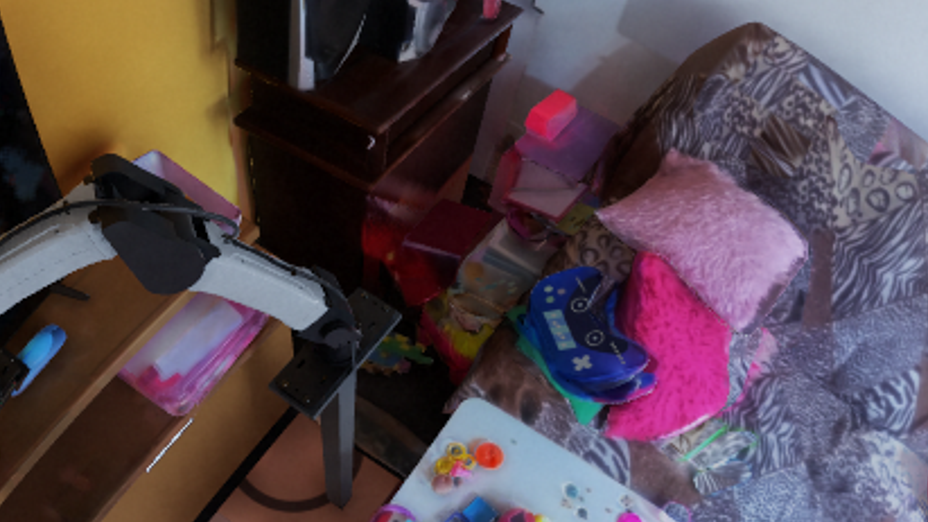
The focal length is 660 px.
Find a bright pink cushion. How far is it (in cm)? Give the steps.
Pixel: (655, 297)
Edges: (661, 438), (677, 273)
Apparent size = √((677 − 661)² + (438 − 273)²) = 166 px
True size ≈ 31.1 cm
Depth = focal length × true size ÷ apparent size = 660 × 31.1 ÷ 166 = 123.7 cm
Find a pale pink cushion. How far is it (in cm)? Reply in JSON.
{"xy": [673, 220], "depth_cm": 117.7}
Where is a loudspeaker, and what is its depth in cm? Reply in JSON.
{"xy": [305, 16], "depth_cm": 97.9}
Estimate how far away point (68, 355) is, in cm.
82.7
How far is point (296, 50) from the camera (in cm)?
104.4
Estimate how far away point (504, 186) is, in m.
1.535
